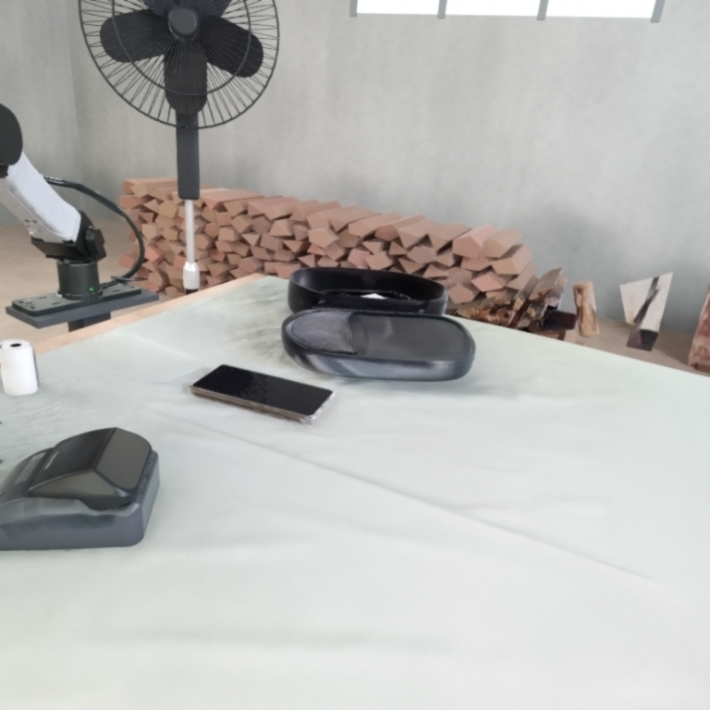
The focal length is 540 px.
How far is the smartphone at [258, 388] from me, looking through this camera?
around 67.4 centimetres
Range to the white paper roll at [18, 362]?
around 61.2 centimetres
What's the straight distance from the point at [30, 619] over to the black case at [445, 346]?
around 61.4 centimetres
